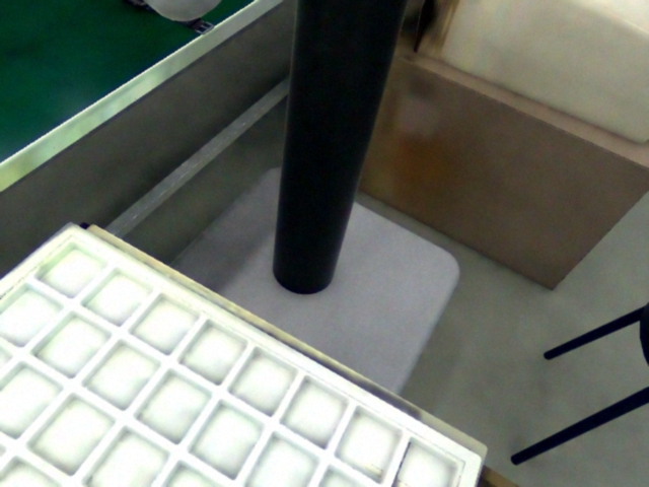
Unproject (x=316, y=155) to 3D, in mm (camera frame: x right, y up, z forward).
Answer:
(-11, 123, 694)

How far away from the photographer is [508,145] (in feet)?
3.857

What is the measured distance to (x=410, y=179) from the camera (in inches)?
55.21

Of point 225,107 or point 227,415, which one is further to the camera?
point 225,107

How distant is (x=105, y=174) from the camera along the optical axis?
56.73 inches

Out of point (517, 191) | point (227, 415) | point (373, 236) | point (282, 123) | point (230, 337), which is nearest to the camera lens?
point (227, 415)

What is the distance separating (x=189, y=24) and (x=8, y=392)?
461 millimetres

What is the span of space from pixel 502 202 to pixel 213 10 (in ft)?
2.971

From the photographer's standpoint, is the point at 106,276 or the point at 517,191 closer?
the point at 106,276

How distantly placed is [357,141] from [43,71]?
0.384 meters

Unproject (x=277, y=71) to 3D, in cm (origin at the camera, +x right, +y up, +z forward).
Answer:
(-17.7, 64.6, 185.5)

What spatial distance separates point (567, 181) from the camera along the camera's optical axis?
1.158 metres

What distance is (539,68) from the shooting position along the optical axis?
1074 mm

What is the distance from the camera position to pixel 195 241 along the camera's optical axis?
1.031 meters

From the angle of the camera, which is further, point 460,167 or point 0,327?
point 460,167

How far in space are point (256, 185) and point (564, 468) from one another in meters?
0.949

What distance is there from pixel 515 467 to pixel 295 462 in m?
0.845

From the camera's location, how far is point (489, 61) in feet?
3.671

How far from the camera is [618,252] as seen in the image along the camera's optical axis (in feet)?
5.042

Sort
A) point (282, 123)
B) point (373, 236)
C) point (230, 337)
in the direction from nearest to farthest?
point (230, 337), point (373, 236), point (282, 123)

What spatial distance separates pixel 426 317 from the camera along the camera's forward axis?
0.995 meters

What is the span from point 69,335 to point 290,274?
497 millimetres

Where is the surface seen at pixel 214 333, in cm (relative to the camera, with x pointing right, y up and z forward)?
(-11.3, -9.3, 50.9)
